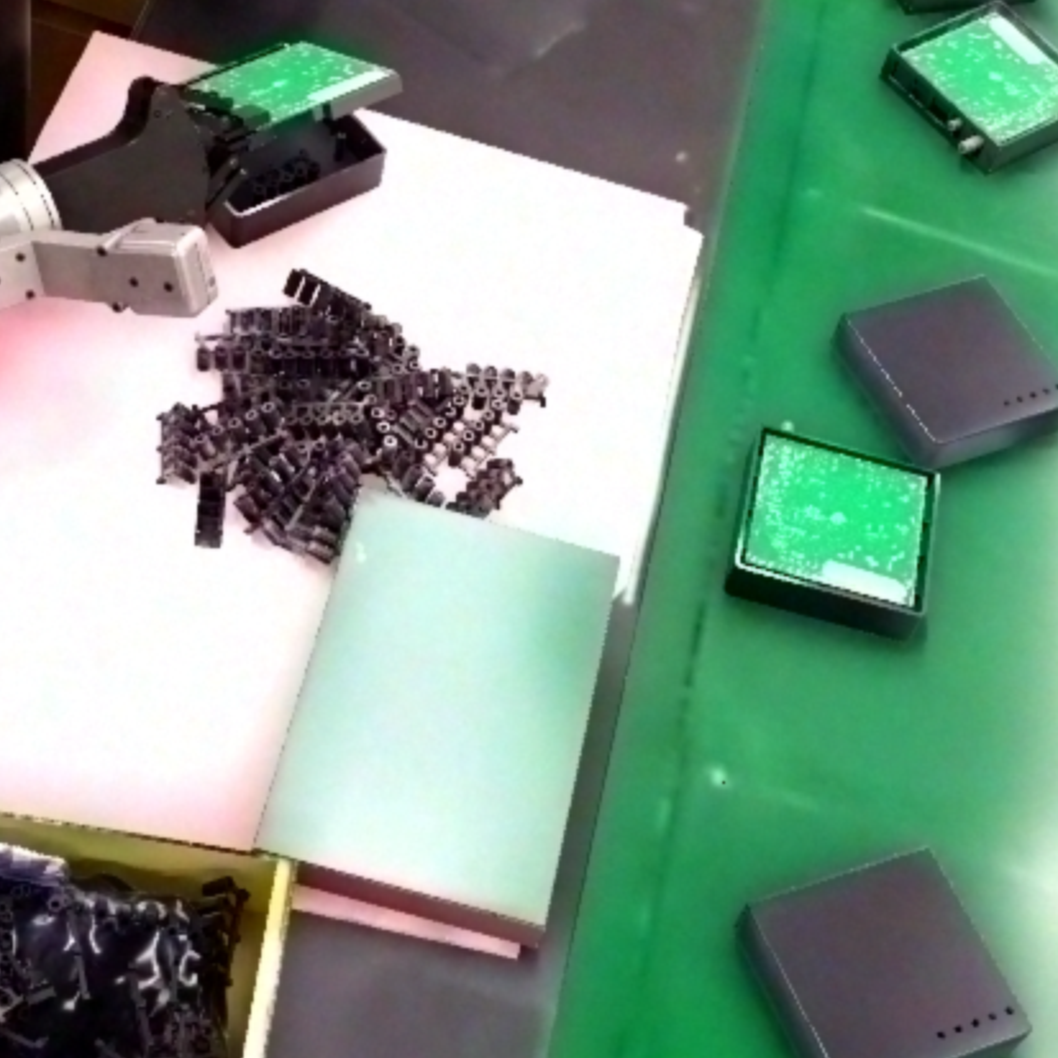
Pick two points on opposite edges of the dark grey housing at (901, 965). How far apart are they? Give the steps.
Actual size ≈ 11.4 cm
Opposite edges: (781, 1027), (975, 929)
Size in pixels = √((975 − 781)² + (1027 − 929)²) = 217 px
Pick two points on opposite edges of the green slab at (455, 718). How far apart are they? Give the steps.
Actual size ≈ 14.3 cm
Opposite edges: (304, 678), (581, 753)
Size in pixels = √((581 − 304)² + (753 − 678)²) = 287 px
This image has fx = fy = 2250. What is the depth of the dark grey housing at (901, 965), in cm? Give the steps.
Depth = focal length × actual size / size in pixels = 2250 × 11.4 / 217 = 118.2 cm
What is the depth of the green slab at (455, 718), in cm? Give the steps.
Depth = focal length × actual size / size in pixels = 2250 × 14.3 / 287 = 112.1 cm
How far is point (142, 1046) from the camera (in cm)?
97.3
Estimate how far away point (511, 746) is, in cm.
111.8
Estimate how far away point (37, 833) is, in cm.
102.0
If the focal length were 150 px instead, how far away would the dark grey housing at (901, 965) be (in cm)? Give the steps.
Depth = focal length × actual size / size in pixels = 150 × 11.4 / 217 = 7.9 cm
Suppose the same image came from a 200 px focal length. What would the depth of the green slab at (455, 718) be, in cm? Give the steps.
Depth = focal length × actual size / size in pixels = 200 × 14.3 / 287 = 10.0 cm
